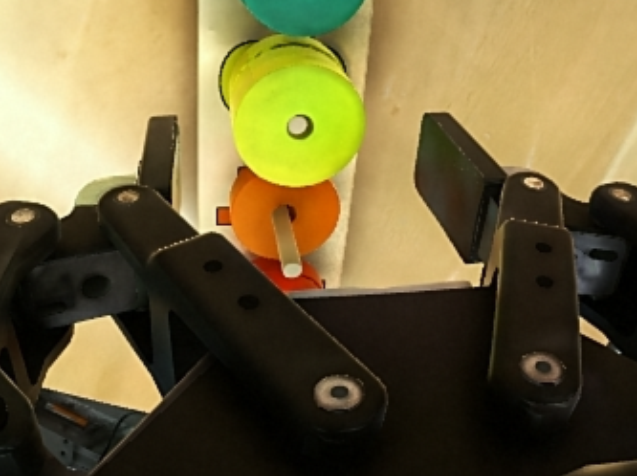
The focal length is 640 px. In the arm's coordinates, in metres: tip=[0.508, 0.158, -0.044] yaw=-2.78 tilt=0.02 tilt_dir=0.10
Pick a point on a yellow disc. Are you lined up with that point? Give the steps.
Yellow disc: at (328, 111)
Where the gripper would land: (291, 123)
Offset right in the picture ≈ 0.010 m
Offset up in the picture ≈ 0.004 m
Picture right, in the arm's axes = (cos(yaw), sin(yaw)) = (cos(-2.78), sin(-2.78)) = (-0.935, -0.354)
Picture up, in the arm's axes = (-sin(yaw), cos(yaw)) = (0.354, -0.935)
Move = offset right × picture right + offset up × picture up = 0.010 × (-0.935, -0.354) + 0.004 × (0.354, -0.935) = (-0.008, -0.007) m
Goal = tip + move = (0.508, 0.158) + (-0.008, -0.007) = (0.500, 0.151) m
Distance to move = √((-0.008)² + (-0.007)²) = 0.011 m
Lined up (within 0.02 m)? 0.011 < 0.02, so yes
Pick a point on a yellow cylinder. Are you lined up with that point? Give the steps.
Yellow cylinder: at (285, 41)
Where the gripper would land: (291, 123)
Offset right in the picture ≈ 0.001 m
Offset up in the picture ≈ 0.018 m
Picture right, in the arm's axes = (cos(yaw), sin(yaw)) = (cos(-2.78), sin(-2.78)) = (-0.935, -0.354)
Picture up, in the arm's axes = (-sin(yaw), cos(yaw)) = (0.354, -0.935)
Move = offset right × picture right + offset up × picture up = 0.001 × (-0.935, -0.354) + 0.018 × (0.354, -0.935) = (0.005, -0.017) m
Goal = tip + move = (0.508, 0.158) + (0.005, -0.017) = (0.513, 0.141) m
Distance to move = √(0.005² + (-0.017)²) = 0.018 m
Lined up (within 0.02 m)? 0.018 < 0.02, so yes
